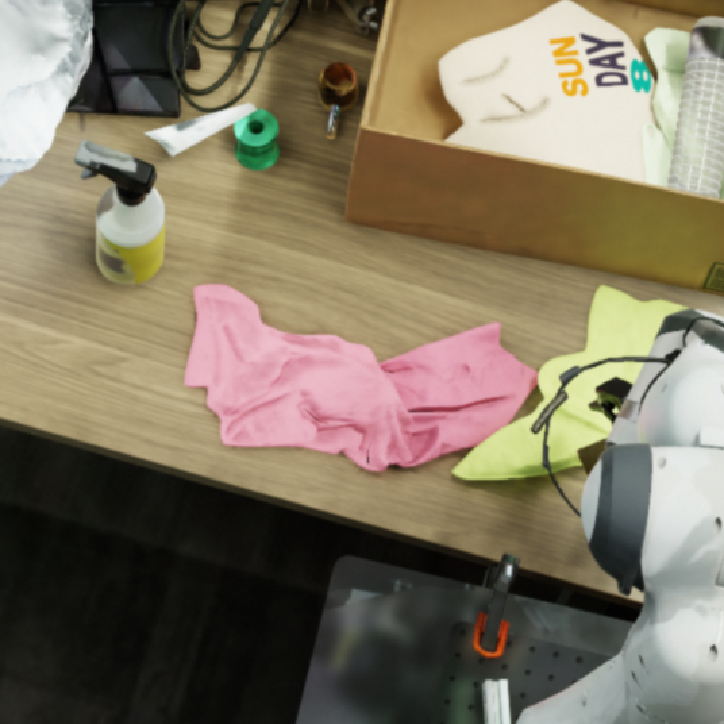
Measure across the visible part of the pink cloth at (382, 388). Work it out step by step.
Actual span ≈ 37.3 cm
Endpoints: (187, 362), (519, 407)
Span in the image = √((519 - 187)² + (407 - 362)²) = 335 px
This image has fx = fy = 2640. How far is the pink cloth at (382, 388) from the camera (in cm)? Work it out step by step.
Distance from the camera = focal length · actual span / span in the image = 2640 · 37.3 / 335 = 293.9 cm
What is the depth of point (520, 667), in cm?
276.5
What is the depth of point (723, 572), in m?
2.107
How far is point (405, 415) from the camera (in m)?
2.911
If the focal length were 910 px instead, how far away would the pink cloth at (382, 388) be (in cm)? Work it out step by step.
Distance from the camera = focal length · actual span / span in the image = 910 · 37.3 / 335 = 101.3 cm
